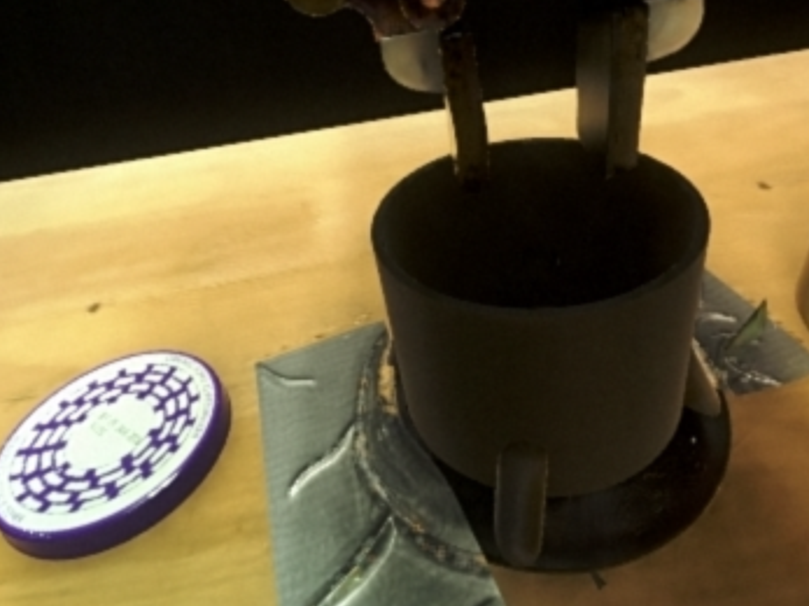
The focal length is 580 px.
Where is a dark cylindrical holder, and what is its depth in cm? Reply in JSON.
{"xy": [618, 388], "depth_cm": 12.2}
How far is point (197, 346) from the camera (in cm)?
21.1
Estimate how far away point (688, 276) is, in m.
0.117
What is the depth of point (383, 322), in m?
0.210
